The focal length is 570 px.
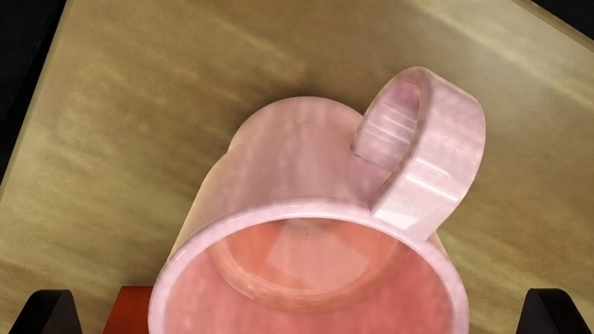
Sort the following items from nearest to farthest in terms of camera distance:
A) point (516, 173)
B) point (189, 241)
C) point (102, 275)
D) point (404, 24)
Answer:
point (189, 241), point (404, 24), point (516, 173), point (102, 275)

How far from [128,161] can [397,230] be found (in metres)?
0.10

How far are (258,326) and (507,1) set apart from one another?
0.338 feet

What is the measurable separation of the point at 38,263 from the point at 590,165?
17.5 centimetres

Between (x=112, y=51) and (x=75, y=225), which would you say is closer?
(x=112, y=51)

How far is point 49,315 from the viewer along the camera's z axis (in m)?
0.10

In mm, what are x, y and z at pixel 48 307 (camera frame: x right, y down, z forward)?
(-43, 24, 99)

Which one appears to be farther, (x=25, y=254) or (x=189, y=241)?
(x=25, y=254)

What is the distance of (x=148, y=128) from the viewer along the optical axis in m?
0.16

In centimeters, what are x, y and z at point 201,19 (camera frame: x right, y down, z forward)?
(-2.4, -3.8, 14.6)

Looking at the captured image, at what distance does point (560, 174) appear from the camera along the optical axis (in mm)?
167

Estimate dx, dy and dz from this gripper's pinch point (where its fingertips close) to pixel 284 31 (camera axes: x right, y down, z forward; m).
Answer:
(-0.004, -0.059, 0.025)

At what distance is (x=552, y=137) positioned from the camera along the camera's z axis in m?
0.16

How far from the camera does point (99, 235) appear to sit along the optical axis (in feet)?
0.59

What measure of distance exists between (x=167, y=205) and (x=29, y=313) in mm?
78

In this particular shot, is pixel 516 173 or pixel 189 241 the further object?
pixel 516 173

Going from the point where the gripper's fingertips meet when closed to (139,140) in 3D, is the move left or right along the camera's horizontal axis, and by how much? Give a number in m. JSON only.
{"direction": "left", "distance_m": 0.046}

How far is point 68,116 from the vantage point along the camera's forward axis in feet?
0.52

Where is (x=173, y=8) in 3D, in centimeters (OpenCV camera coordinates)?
(-3.1, -4.0, 14.4)

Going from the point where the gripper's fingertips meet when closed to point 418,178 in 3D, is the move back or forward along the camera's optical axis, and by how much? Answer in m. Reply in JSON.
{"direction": "back", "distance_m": 0.030}

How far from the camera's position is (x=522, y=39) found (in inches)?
5.81

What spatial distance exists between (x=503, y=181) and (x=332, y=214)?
92 mm

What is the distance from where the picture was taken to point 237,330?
5.45 inches

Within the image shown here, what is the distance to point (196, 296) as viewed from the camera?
13.1cm

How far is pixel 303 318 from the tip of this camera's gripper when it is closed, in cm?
3.2

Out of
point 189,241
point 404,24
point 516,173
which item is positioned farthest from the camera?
point 516,173

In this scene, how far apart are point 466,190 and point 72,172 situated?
0.396ft
